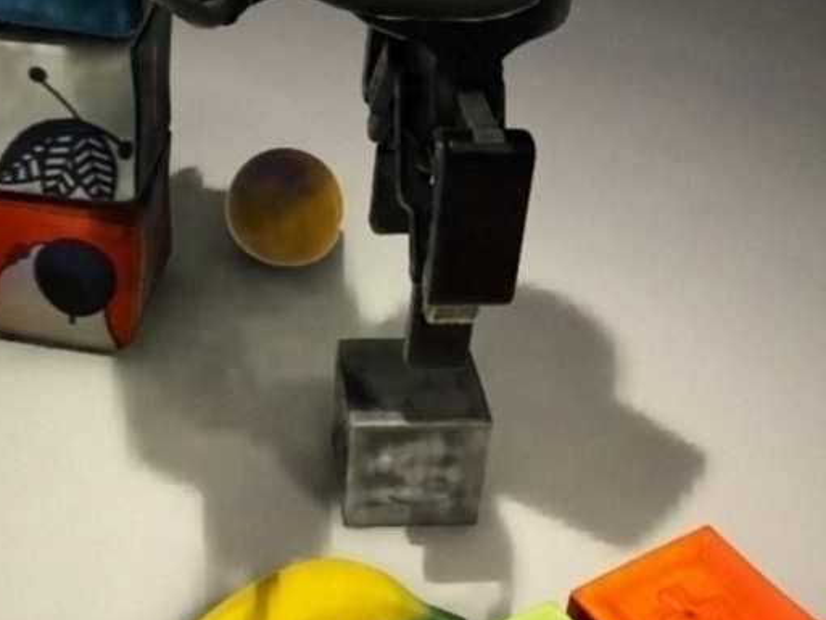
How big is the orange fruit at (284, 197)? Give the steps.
True size ~ 5.7 cm
Opposite edges: (284, 148), (284, 265)
Size in the image = 265 - 148 = 117 px
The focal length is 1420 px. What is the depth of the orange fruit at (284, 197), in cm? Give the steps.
Distance from the camera = focal length * true size / size in the image = 1420 * 5.7 / 117 = 69.2 cm
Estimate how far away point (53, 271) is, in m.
0.62
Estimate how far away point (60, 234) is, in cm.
60.8
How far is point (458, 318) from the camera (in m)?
0.46
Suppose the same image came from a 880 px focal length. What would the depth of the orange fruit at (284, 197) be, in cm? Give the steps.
Distance from the camera = focal length * true size / size in the image = 880 * 5.7 / 117 = 42.9 cm
